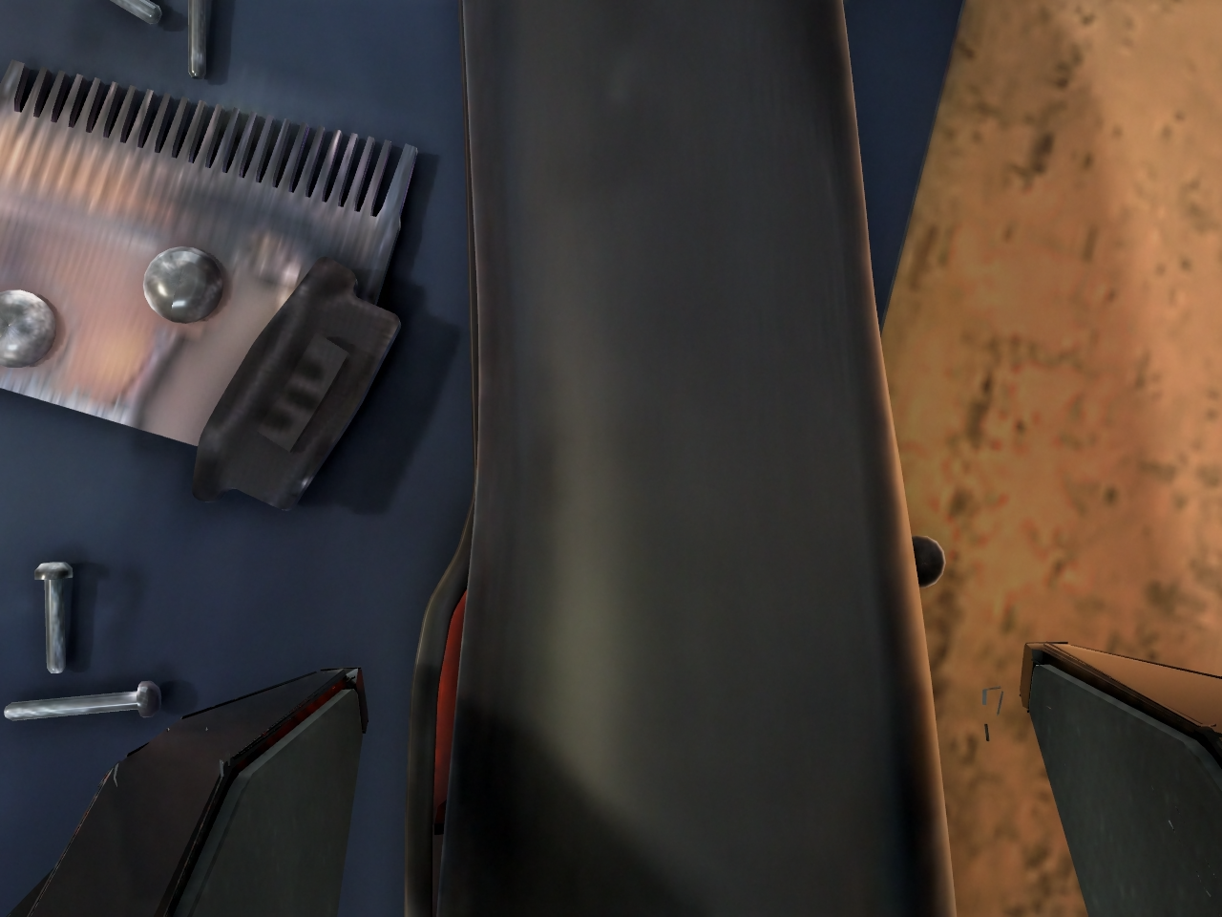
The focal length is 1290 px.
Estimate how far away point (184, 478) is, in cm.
14.2
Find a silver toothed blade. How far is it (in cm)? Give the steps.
Location: (53, 178)
Edge pixels: (142, 430), (205, 133)
Span in pixels = √((205 − 142)² + (430 − 133)²) = 304 px
Physical span ≈ 3.4 cm
Depth = focal length × physical span ÷ span in pixels = 1290 × 3.4 ÷ 304 = 14.4 cm
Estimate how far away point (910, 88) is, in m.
0.154
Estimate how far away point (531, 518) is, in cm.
9.9
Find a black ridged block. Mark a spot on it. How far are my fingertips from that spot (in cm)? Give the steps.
Where the fingertips would meet: pixel (691, 678), depth ≈ 10.7 cm
Black ridged block: pixel (317, 338), depth ≈ 13.4 cm
Forward = object depth − fingertip depth = 13.4 − 10.7 = 2.7 cm
Right of the fingertips ≈ -3.7 cm
Down from the fingertips ≈ -3.1 cm
Distance = √(forward² + right² + down²) = √(2.7² + (-3.7)² + (-3.1)²) = 5.5 cm
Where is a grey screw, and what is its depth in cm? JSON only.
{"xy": [194, 63], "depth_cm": 14.3}
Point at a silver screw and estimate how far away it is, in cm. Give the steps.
Location: (144, 703)
Edge pixels: (11, 702), (161, 698)
Span in pixels = √((161 − 11)² + (702 − 698)²) = 150 px
Physical span ≈ 1.6 cm
Depth = focal length × physical span ÷ span in pixels = 1290 × 1.6 ÷ 150 = 13.8 cm
